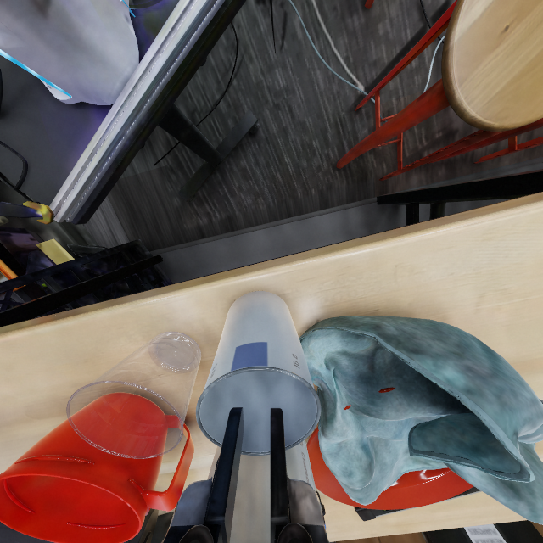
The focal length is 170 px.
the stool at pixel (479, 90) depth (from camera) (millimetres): 371
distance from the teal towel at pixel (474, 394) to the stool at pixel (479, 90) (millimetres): 627
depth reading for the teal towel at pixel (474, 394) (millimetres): 91
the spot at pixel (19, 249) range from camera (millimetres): 816
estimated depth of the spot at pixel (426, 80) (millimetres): 863
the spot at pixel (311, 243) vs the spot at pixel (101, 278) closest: spot at pixel (101, 278)
